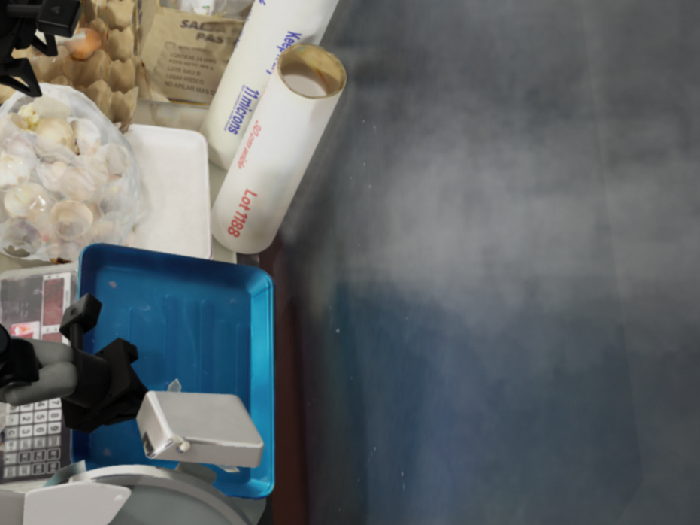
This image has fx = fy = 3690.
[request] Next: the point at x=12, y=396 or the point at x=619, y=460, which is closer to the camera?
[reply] The point at x=619, y=460.
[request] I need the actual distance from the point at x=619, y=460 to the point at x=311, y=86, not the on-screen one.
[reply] They're about 1.20 m apart.
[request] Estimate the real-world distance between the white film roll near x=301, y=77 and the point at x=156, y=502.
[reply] Estimated: 0.75 m.
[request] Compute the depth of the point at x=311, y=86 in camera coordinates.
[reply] Its depth is about 4.35 m.
